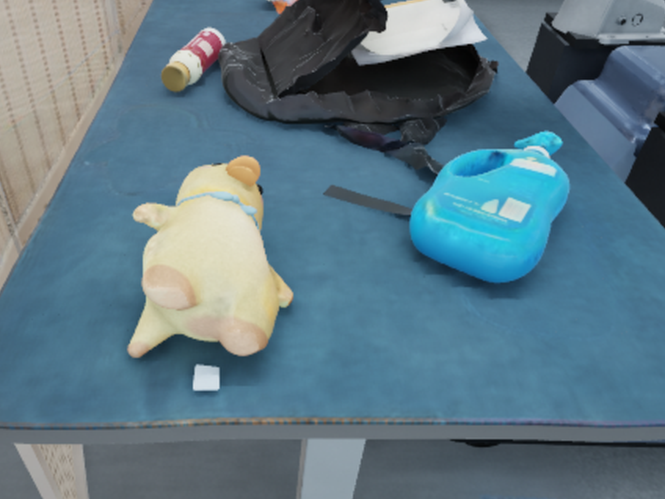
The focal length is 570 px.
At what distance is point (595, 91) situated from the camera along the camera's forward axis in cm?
115.2

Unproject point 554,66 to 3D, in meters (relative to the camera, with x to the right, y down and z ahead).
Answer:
(0.452, -0.373, 1.258)

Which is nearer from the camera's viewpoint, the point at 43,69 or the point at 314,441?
the point at 314,441

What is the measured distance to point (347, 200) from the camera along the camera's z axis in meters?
0.691

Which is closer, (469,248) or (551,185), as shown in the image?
(469,248)

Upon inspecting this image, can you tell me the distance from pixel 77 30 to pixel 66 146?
0.210 meters

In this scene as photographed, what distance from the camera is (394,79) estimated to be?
0.994m

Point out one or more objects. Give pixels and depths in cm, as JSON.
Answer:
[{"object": "thin white booklet", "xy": [411, 16], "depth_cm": 98.5}, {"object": "black backpack", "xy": [309, 35], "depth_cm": 93.4}, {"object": "yellow plush toy", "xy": [207, 258], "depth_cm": 43.3}, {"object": "blue pump bottle", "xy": [504, 242], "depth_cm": 56.1}]

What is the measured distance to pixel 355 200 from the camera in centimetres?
69.2

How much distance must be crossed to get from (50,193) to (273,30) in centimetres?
50.9

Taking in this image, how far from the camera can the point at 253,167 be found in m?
0.538

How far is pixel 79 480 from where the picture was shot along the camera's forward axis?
1047 millimetres

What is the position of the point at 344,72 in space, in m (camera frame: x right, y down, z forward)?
(0.017, -0.299, 1.007)

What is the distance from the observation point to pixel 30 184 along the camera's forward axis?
99.3cm

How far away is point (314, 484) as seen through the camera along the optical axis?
0.823m

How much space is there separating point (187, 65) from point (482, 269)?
22.66 inches

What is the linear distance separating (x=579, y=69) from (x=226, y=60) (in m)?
0.753

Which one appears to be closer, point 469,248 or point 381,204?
point 469,248
